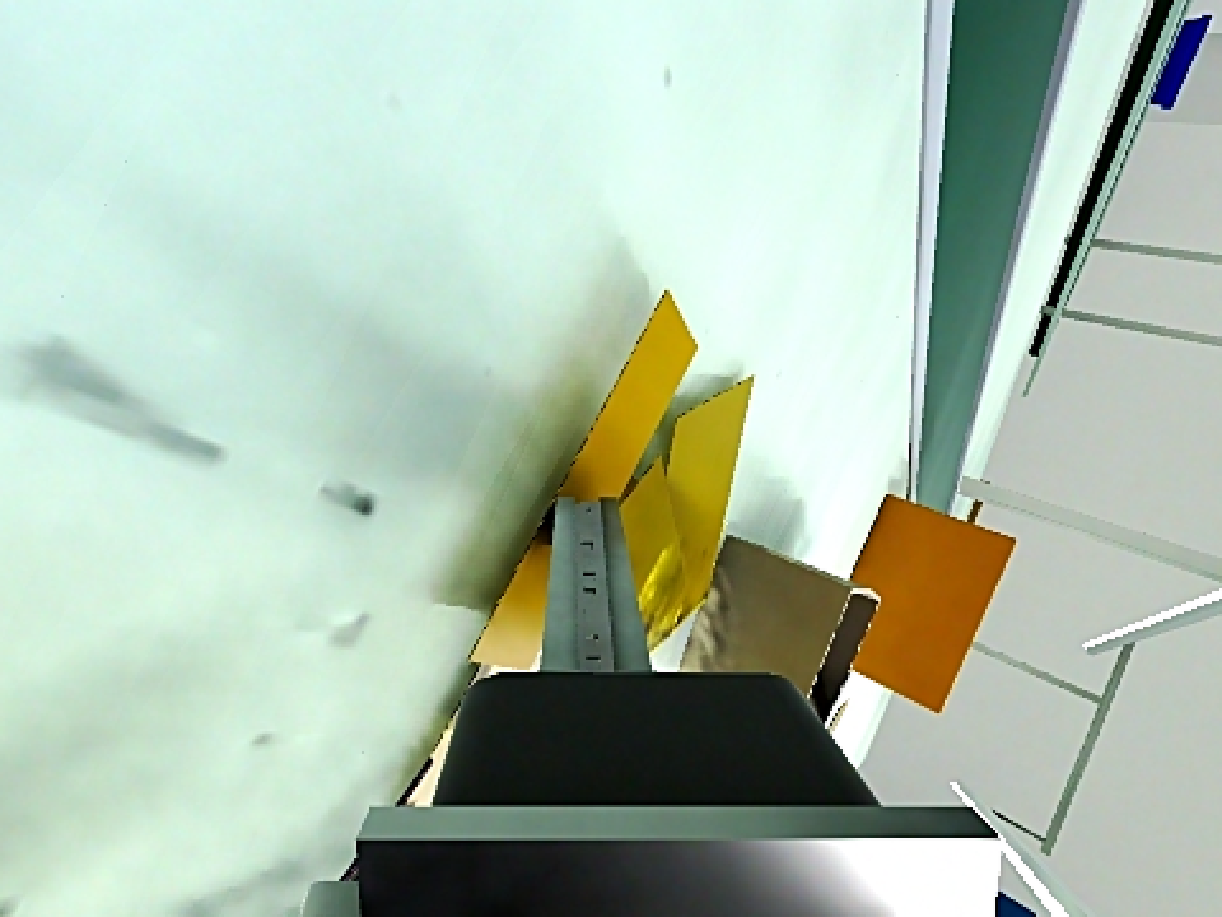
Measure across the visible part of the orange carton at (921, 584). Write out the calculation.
Physical span ≈ 16.5 cm
Edges: (878, 682), (951, 517)
Span in pixels = sqrt((951 - 878)^2 + (682 - 517)^2) = 180 px
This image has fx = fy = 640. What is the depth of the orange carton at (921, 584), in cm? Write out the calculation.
Distance from the camera = focal length * physical span / span in pixels = 640 * 16.5 / 180 = 58.7 cm
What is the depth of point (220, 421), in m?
0.09
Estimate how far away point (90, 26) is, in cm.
6.3
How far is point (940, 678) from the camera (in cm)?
56.9
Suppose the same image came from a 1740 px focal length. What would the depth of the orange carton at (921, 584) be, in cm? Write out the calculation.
Distance from the camera = focal length * physical span / span in pixels = 1740 * 16.5 / 180 = 159.5 cm
